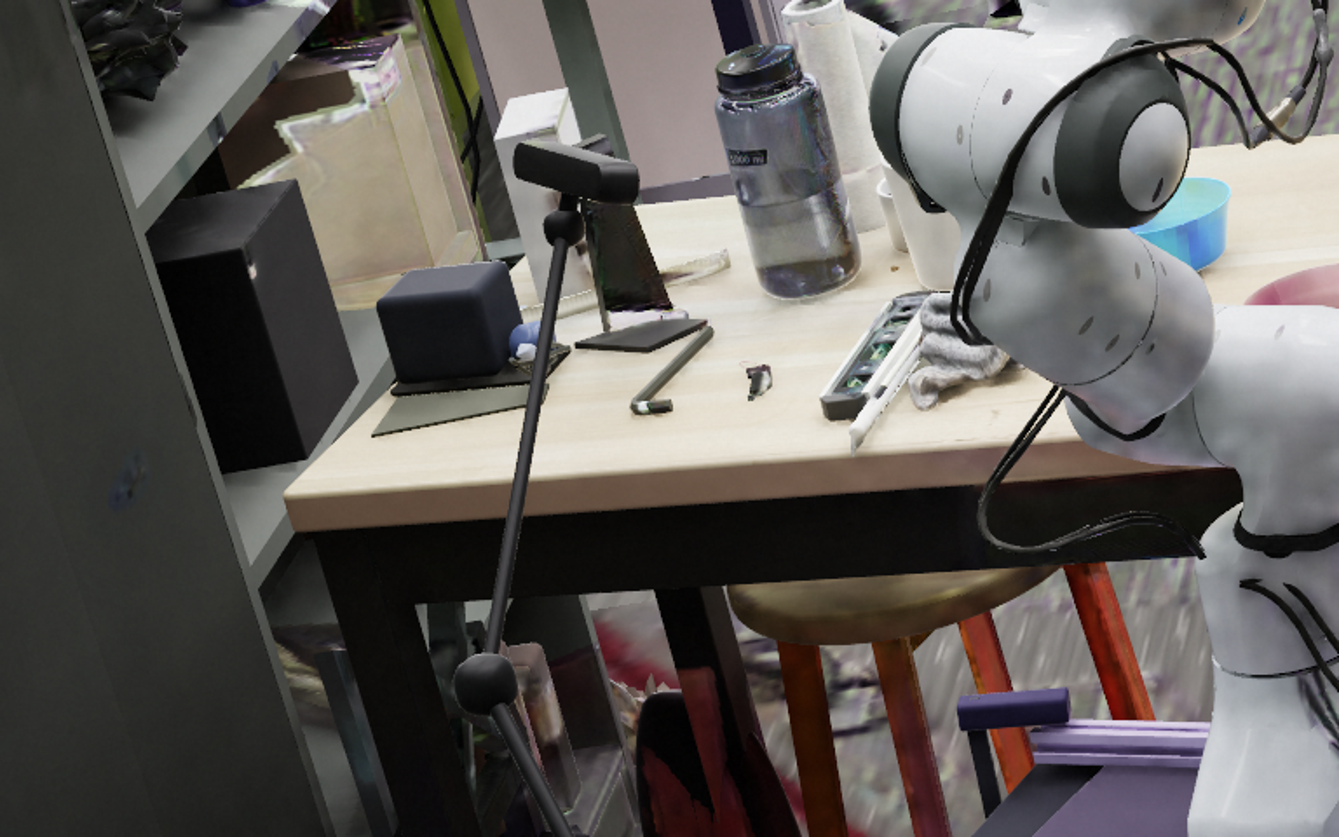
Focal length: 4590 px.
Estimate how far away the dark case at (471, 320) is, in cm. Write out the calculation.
True size ≈ 12.0 cm
Opposite edges: (381, 330), (521, 315)
Size in the image = √((521 − 381)² + (330 − 315)²) = 141 px
Depth = focal length × true size / size in the image = 4590 × 12.0 / 141 = 390.6 cm
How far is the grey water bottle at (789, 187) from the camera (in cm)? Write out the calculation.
True size ≈ 18.4 cm
Opposite edges: (765, 90), (816, 296)
Size in the image = √((816 − 765)² + (296 − 90)²) = 212 px
Depth = focal length × true size / size in the image = 4590 × 18.4 / 212 = 398.4 cm
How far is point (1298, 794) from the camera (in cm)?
310.6
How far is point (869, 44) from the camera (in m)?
4.005
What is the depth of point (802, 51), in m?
3.964
